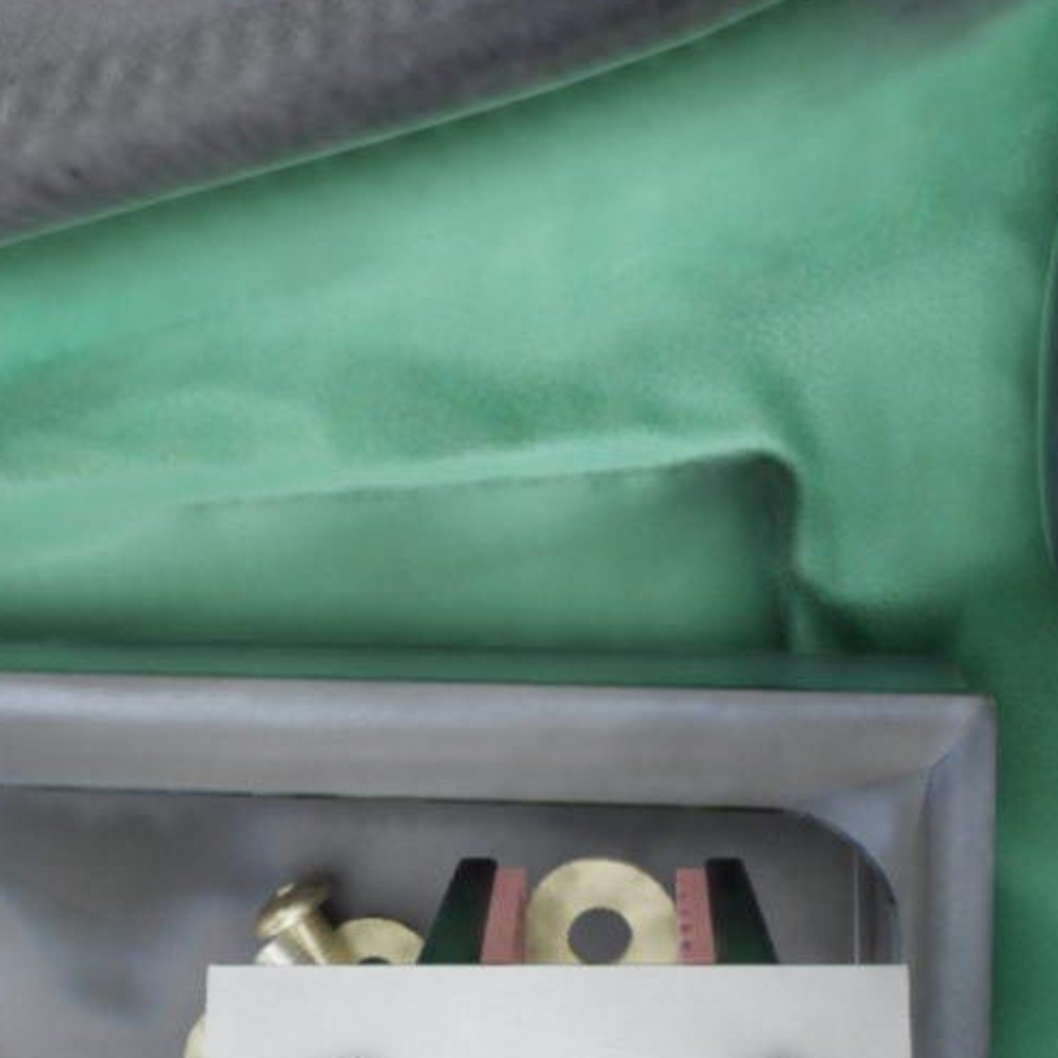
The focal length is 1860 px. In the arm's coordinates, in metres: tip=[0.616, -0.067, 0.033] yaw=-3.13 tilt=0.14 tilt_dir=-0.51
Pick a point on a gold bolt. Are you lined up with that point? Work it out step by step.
Gold bolt: at (294, 916)
Where the gripper would land: (643, 845)
Error right in the image ≈ -0.043 m
Error up in the image ≈ -0.008 m
Image right, in the arm's axes = (cos(yaw), sin(yaw)) = (cos(-3.13), sin(-3.13)) = (-1.000, -0.012)
Image up, in the arm's axes = (-sin(yaw), cos(yaw)) = (0.012, -1.000)
Move = error right × image right + error up × image up = -0.043 × (-1.000, -0.012) + (-0.008) × (0.012, -1.000) = (0.043, 0.009) m
Target = tip + move = (0.616, -0.067) + (0.043, 0.009) = (0.659, -0.058) m
Length of the move = √(0.043² + 0.009²) = 0.044 m
Lined up (within 0.02 m)? 0.044 ≥ 0.02, so no
